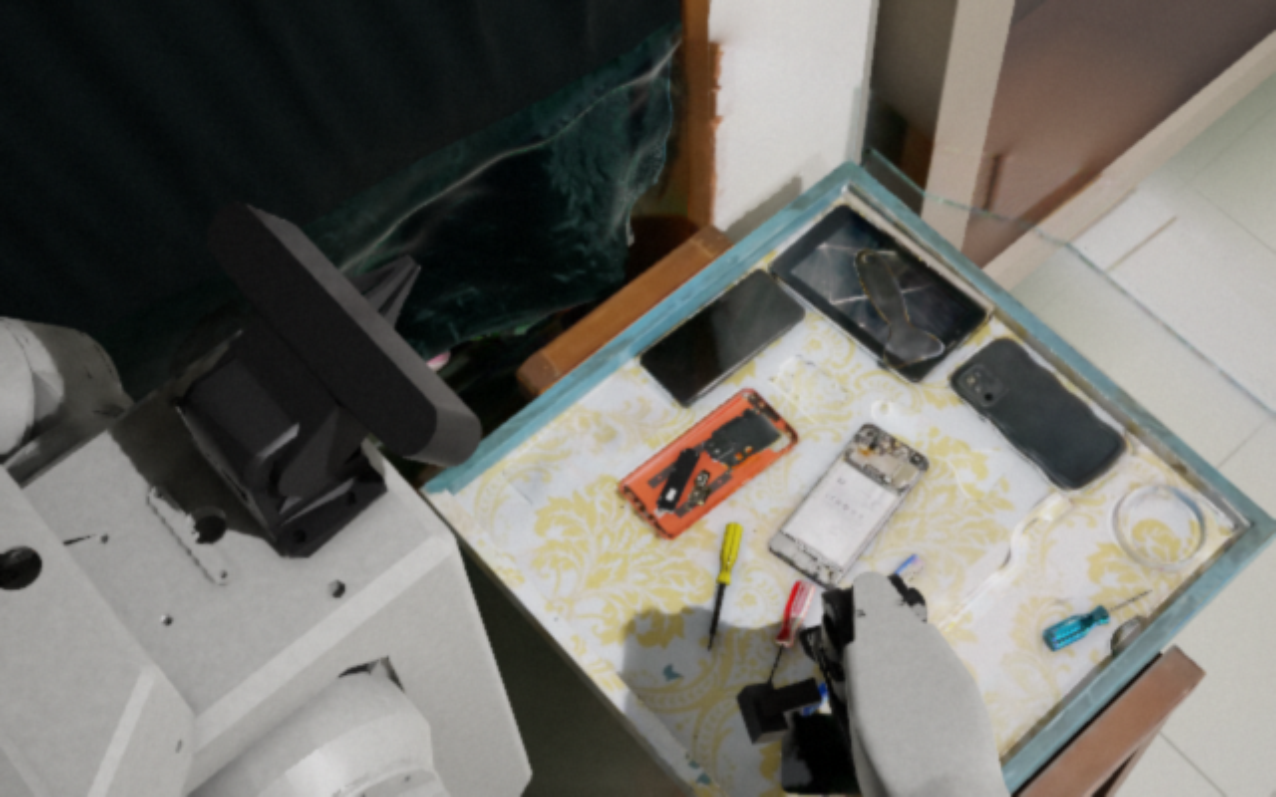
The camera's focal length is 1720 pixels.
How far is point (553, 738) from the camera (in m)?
2.00
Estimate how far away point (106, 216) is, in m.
1.28
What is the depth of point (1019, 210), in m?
2.15
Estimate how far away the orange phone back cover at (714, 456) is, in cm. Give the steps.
Physical span ≈ 16.7 cm
Endpoints: (641, 513), (774, 410)
Span in pixels = √((774 - 641)² + (513 - 410)²) = 168 px
Distance from the camera = focal length · physical span / span in pixels = 1720 · 16.7 / 168 = 171.0 cm
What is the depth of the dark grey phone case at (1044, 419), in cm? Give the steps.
Physical span ≈ 17.0 cm
Endpoints: (973, 354), (1104, 474)
Span in pixels = √((1104 - 973)² + (474 - 354)²) = 178 px
Distance from the camera = focal length · physical span / span in pixels = 1720 · 17.0 / 178 = 164.3 cm
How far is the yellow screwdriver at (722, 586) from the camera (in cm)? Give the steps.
Physical span ≈ 12.4 cm
Endpoints: (709, 651), (735, 522)
Span in pixels = √((735 - 709)² + (651 - 522)²) = 132 px
Distance from the camera = focal length · physical span / span in pixels = 1720 · 12.4 / 132 = 161.6 cm
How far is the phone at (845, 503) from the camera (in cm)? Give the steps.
Physical span ≈ 7.6 cm
Endpoints: (817, 481), (881, 530)
Span in pixels = √((881 - 817)² + (530 - 481)²) = 81 px
Distance from the camera = focal length · physical span / span in pixels = 1720 · 7.6 / 81 = 161.4 cm
